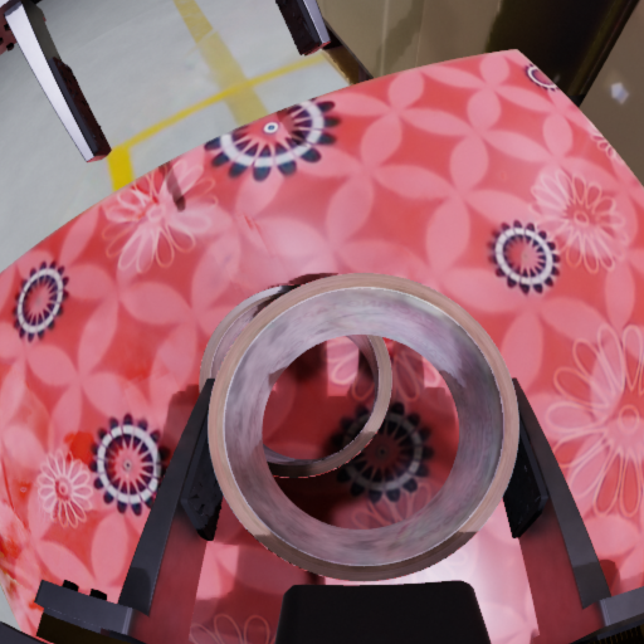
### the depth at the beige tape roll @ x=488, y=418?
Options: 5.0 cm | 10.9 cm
10.9 cm

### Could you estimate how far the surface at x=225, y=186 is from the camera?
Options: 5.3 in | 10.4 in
10.4 in

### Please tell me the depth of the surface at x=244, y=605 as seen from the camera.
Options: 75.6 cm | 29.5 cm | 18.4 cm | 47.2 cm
18.4 cm

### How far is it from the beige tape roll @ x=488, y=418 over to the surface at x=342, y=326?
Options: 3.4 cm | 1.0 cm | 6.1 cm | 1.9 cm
6.1 cm

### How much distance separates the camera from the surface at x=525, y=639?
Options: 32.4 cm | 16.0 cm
16.0 cm

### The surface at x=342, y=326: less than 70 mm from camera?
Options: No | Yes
No

